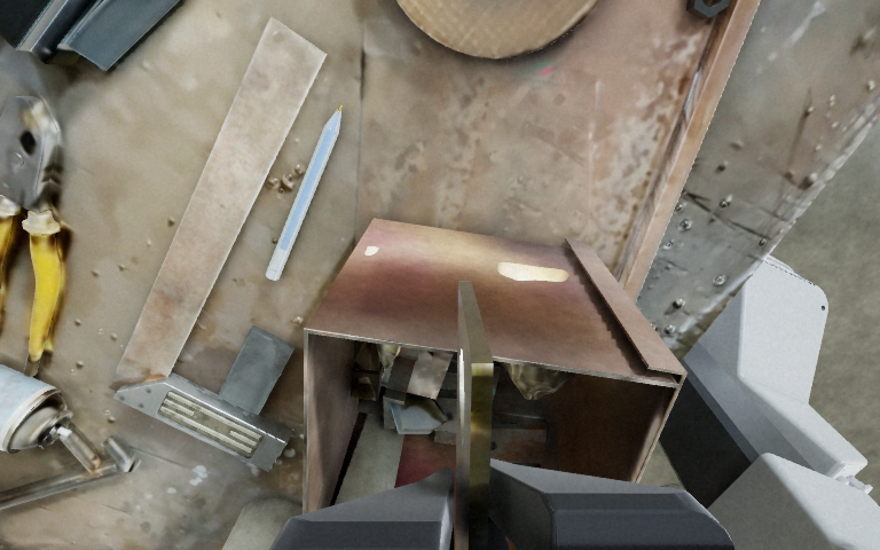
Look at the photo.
[request] Are the jaws nearer the yellow-handled pliers located at (18, 135) or the pen located at (308, 187)?
[reply] the pen
